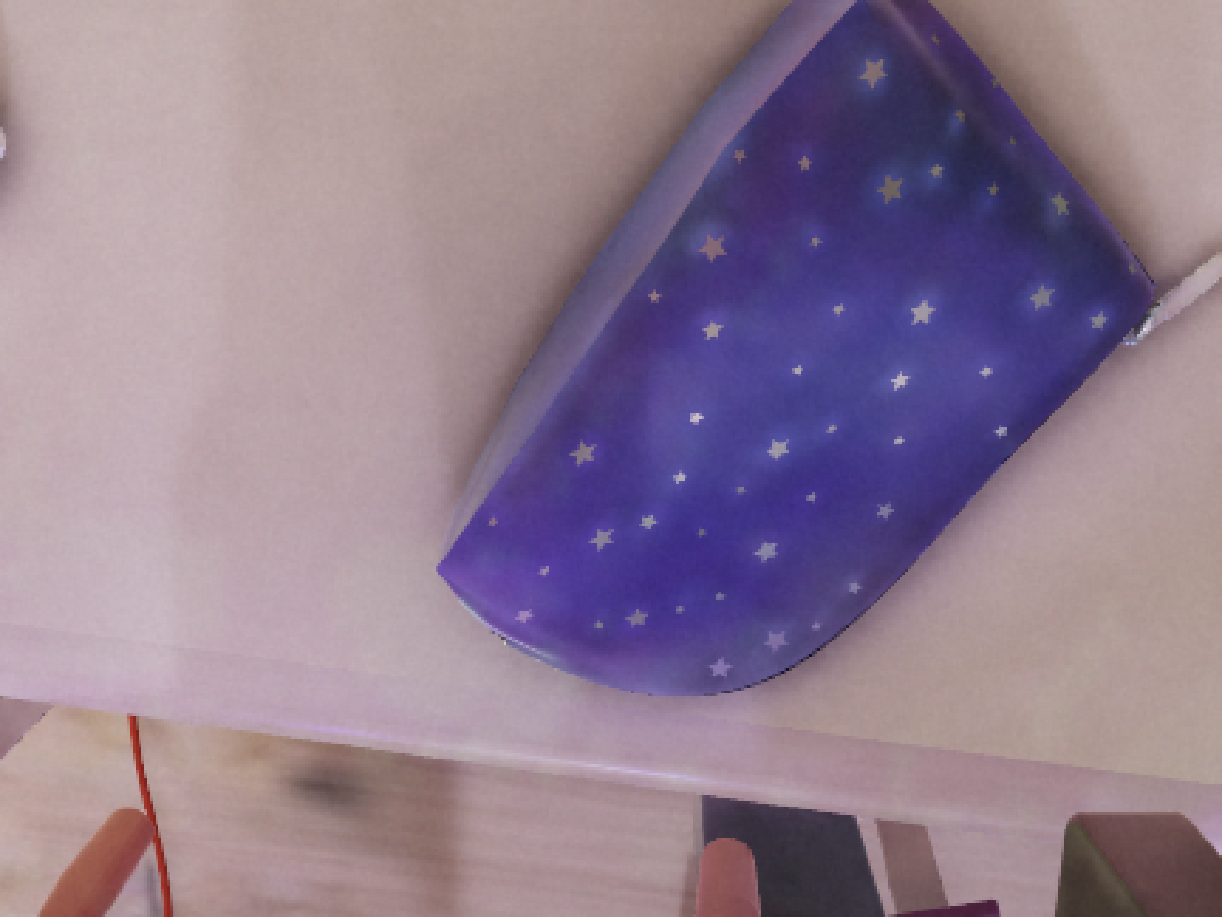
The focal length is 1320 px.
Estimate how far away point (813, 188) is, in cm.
31.0
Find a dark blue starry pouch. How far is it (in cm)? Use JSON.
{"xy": [700, 389], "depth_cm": 32.6}
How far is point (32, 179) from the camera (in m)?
0.389
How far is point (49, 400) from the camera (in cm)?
40.2
